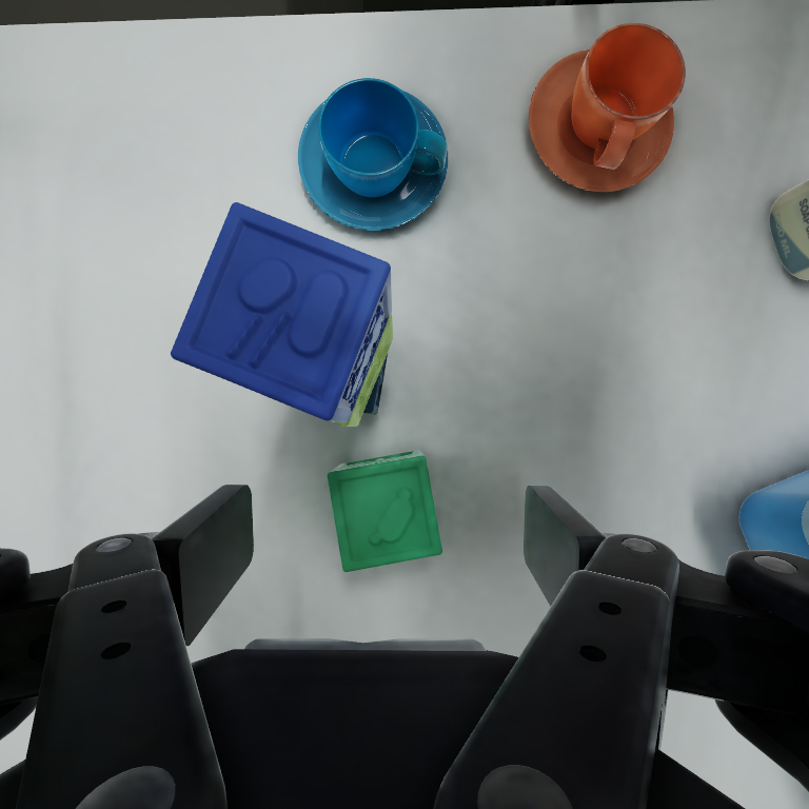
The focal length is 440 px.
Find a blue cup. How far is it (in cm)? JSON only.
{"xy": [370, 129], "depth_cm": 29.0}
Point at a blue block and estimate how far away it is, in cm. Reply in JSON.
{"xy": [283, 294], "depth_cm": 13.7}
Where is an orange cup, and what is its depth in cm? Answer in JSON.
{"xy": [625, 107], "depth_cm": 29.7}
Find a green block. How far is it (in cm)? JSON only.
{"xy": [375, 504], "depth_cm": 23.7}
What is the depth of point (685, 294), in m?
0.299
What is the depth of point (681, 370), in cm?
29.6
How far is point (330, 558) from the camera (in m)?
0.286
